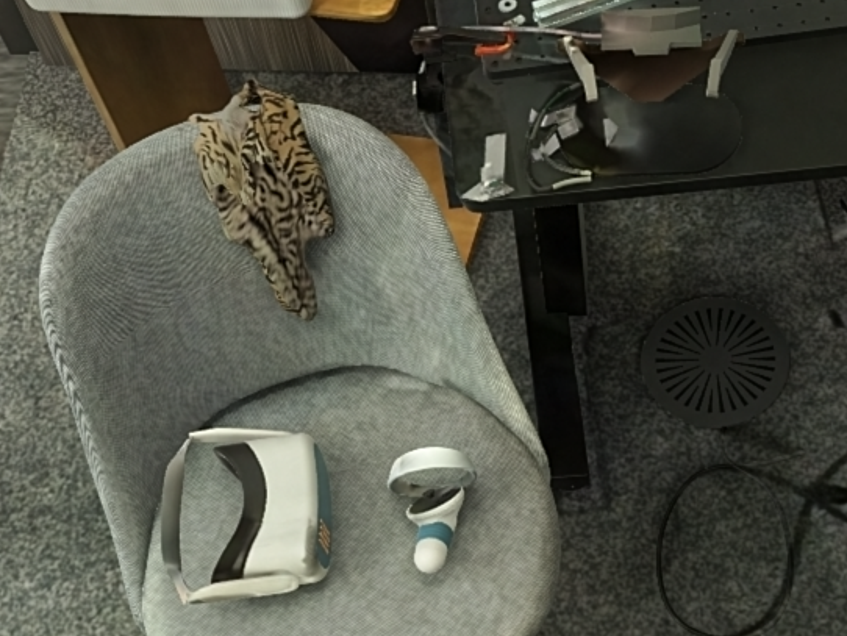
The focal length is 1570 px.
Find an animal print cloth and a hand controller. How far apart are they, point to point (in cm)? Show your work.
Animal print cloth: at (255, 171), depth ~ 161.5 cm
Hand controller: at (428, 516), depth ~ 169.5 cm
Difference in the image plane ~ 40.4 cm
Depth difference = 169.5 - 161.5 = 8.0 cm
Distance = sqrt(difference in the image plane**2 + depth difference**2) = sqrt(40.4**2 + 8.0**2) = 41.2 cm
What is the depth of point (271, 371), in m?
1.841
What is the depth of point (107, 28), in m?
2.140
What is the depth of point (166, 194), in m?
1.639
